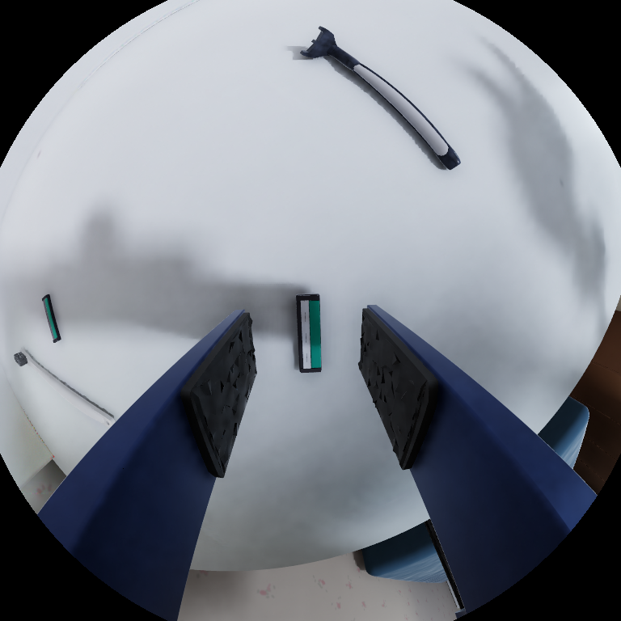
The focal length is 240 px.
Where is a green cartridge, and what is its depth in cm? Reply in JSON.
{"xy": [309, 319], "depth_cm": 10.8}
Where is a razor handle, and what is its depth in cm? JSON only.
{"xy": [390, 95], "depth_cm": 8.4}
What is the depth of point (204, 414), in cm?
3.8
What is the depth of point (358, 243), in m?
0.106
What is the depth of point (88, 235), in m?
0.099
